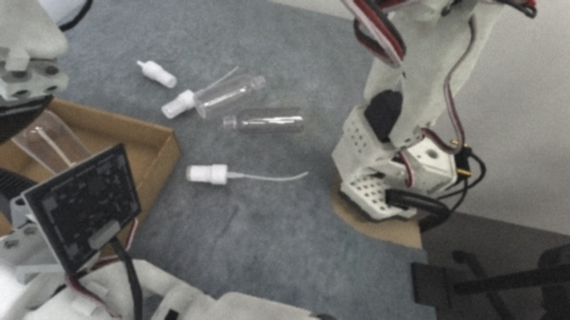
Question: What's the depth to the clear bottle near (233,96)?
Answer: 34.4 centimeters

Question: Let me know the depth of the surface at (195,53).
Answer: 43.0 centimeters

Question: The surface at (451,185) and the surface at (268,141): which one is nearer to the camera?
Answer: the surface at (451,185)

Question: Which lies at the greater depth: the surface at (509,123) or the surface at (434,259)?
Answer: the surface at (434,259)

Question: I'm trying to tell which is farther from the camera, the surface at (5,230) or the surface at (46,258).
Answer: the surface at (5,230)

